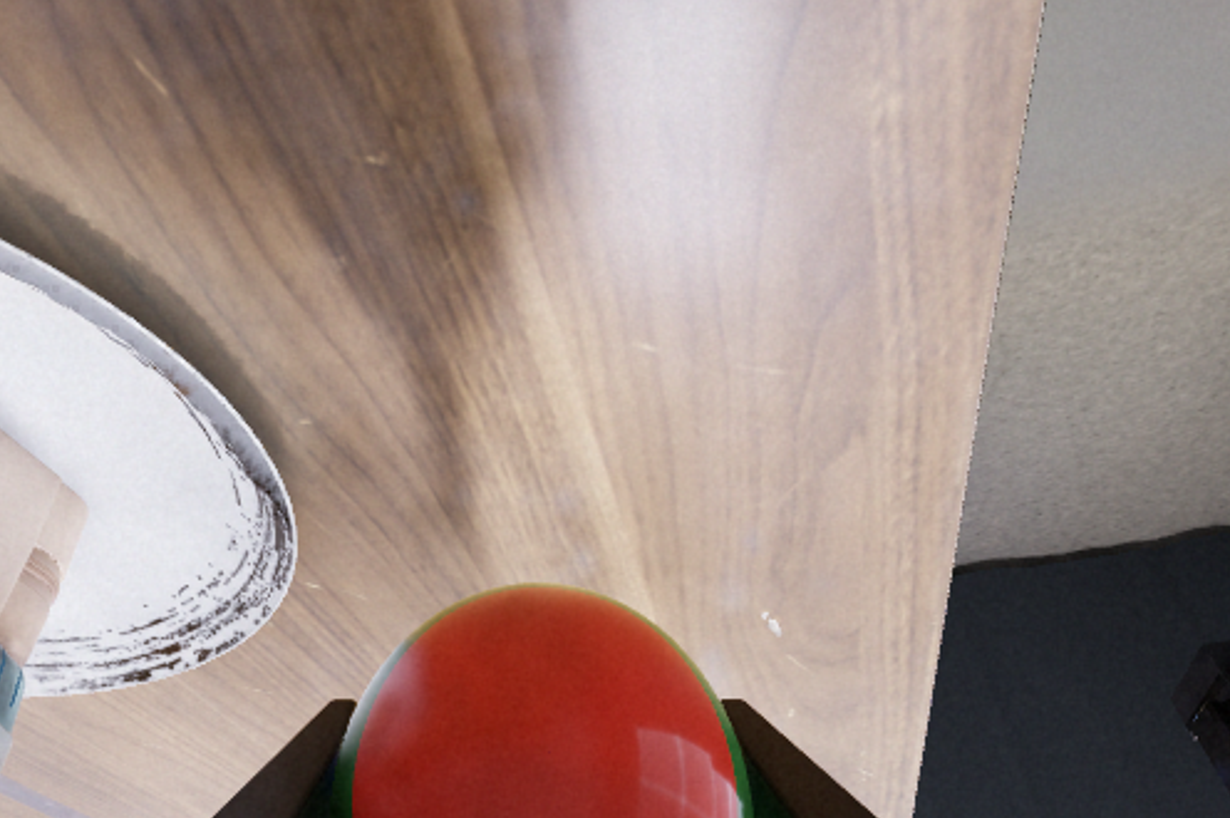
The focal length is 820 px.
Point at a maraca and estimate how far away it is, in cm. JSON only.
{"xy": [626, 811], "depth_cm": 8.8}
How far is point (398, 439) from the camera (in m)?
0.24
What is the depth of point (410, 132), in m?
0.17
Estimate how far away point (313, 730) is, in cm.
11.8
